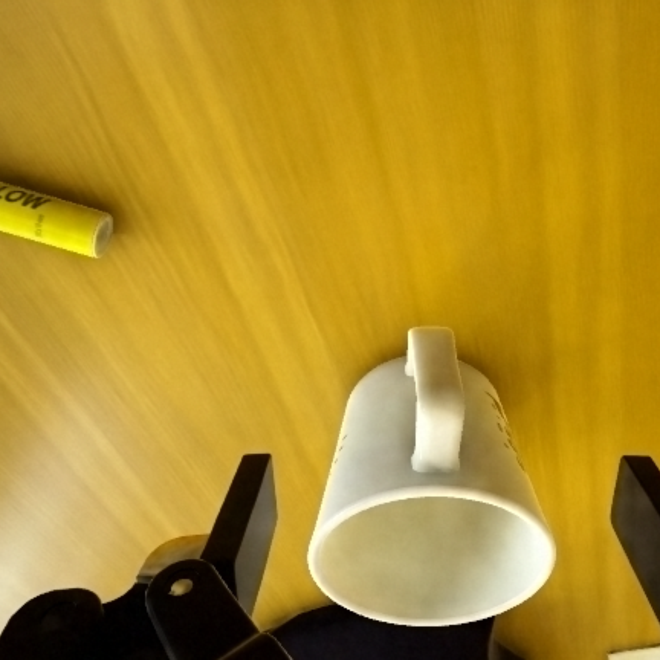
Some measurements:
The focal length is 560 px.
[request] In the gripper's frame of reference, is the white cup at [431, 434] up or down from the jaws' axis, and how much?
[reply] 11 millimetres down
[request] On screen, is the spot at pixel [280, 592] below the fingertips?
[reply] yes
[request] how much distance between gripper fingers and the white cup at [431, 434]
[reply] 30 millimetres
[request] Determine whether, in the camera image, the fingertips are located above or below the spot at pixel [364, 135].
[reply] below
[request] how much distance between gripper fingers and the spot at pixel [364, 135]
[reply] 121 millimetres
